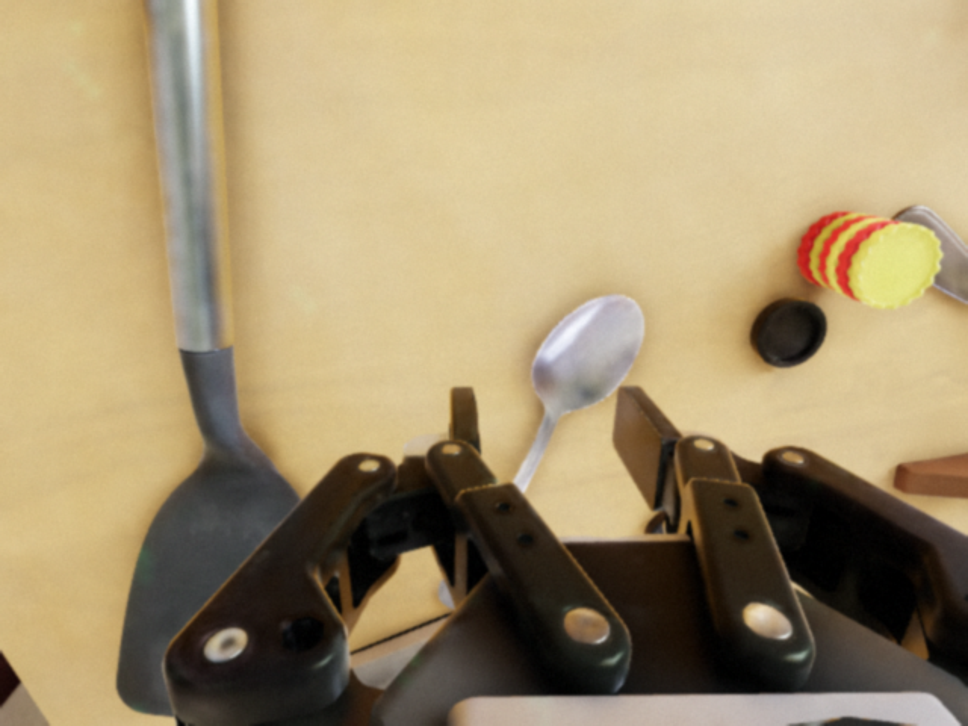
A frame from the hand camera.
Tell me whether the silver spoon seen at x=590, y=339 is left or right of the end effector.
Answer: right
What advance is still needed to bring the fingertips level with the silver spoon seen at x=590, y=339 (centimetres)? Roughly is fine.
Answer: 6 centimetres
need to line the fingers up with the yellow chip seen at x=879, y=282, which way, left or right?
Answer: right
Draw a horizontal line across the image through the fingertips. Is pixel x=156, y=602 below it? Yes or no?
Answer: yes
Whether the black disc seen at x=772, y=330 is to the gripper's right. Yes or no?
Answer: yes
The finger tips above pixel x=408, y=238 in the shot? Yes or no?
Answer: no
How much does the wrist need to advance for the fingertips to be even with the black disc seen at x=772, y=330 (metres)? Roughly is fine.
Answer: 0.07 metres
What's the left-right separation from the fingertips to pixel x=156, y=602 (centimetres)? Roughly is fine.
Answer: left by 17 centimetres
